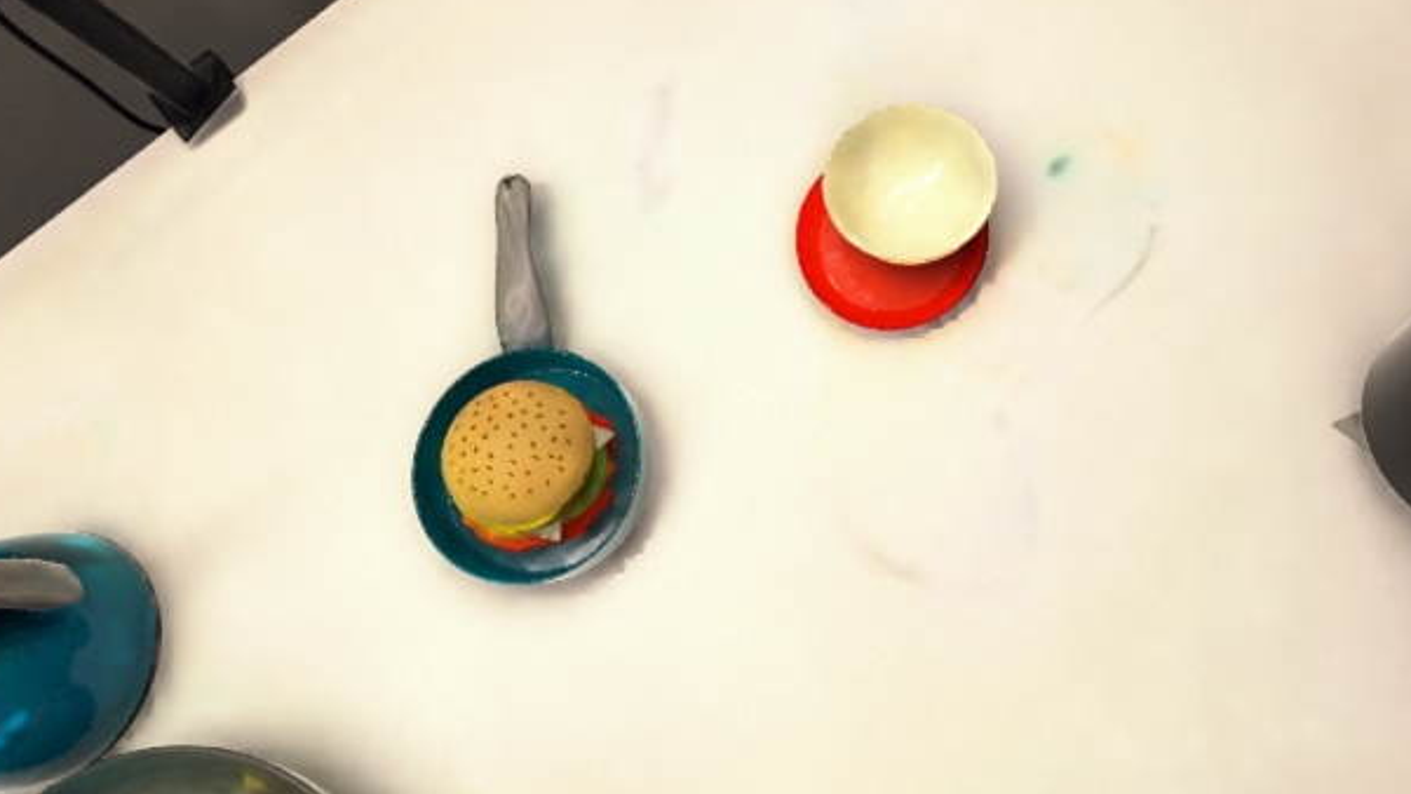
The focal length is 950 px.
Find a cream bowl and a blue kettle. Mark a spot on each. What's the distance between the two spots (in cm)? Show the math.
Cream bowl: at (893, 189), depth ≈ 47.8 cm
Blue kettle: at (90, 616), depth ≈ 44.8 cm
Difference in the image plane ≈ 43.4 cm
Depth difference = 47.8 − 44.8 = 3.0 cm
Distance = √(difference in the image plane² + depth difference²) = √(43.4² + 3.0²) = 43.5 cm
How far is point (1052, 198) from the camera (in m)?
0.478
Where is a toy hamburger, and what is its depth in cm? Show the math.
Location: (555, 466)
Edge pixels: (441, 466), (614, 466)
Size in pixels = 614 − 441 = 173 px
True size ≈ 7.9 cm
Distance = focal length × true size ÷ size in pixels = 950 × 7.9 ÷ 173 = 43.4 cm
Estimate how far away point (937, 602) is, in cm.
43.5
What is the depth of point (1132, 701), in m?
0.413
